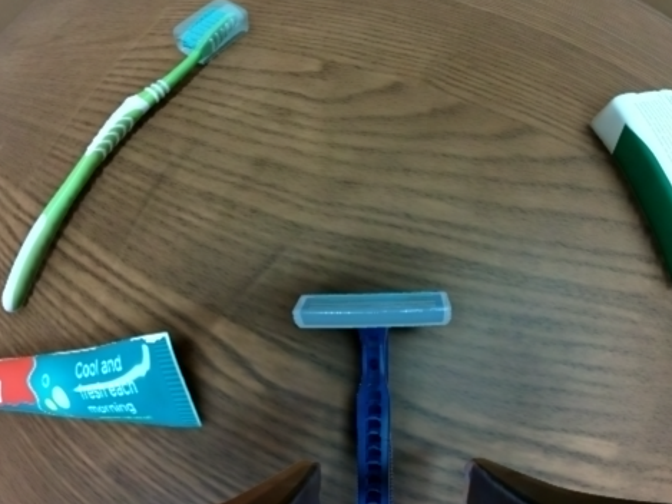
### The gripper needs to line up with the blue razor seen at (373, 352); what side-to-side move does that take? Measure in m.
0.004 meters left.

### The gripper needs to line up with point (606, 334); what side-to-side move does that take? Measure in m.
0.083 meters right.

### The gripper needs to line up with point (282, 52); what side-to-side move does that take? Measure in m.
0.048 meters left.

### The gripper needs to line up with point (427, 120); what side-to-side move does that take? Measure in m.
0.019 meters right.

